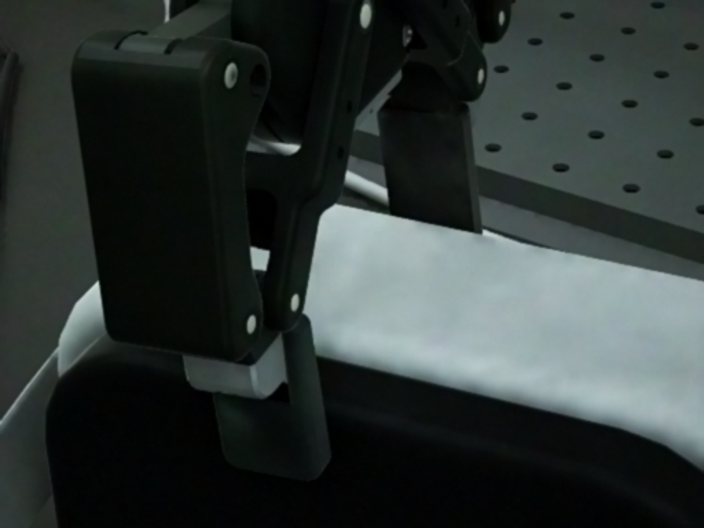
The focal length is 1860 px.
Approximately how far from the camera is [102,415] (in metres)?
0.407

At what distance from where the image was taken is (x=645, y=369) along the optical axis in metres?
0.382

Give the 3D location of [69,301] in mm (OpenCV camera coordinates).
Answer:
(-87, 12, 571)

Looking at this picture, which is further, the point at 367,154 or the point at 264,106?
the point at 367,154

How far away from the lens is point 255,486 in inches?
15.72

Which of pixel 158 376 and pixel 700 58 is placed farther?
pixel 700 58

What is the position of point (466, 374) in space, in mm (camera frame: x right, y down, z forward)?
(24, 23, 386)

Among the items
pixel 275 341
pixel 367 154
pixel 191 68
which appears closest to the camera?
pixel 191 68

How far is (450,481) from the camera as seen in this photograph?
1.231ft

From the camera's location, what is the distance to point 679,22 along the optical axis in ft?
2.278

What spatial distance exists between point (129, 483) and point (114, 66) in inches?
5.08

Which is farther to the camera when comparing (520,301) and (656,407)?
(520,301)

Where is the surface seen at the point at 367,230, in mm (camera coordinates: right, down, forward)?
(4, -8, 430)

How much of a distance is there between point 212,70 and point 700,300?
141 millimetres

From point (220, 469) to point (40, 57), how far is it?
346 mm

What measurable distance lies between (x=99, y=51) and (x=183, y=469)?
0.391 ft

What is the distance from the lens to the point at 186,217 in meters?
0.322

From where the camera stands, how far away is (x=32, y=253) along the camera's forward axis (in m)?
0.595

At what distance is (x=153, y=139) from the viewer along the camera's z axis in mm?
318

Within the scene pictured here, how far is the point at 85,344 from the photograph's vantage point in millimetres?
424

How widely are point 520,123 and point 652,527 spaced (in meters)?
0.291

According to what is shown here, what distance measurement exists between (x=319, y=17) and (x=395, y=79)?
0.136 ft

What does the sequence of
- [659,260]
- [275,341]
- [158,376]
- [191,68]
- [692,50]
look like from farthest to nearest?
[692,50] → [659,260] → [158,376] → [275,341] → [191,68]
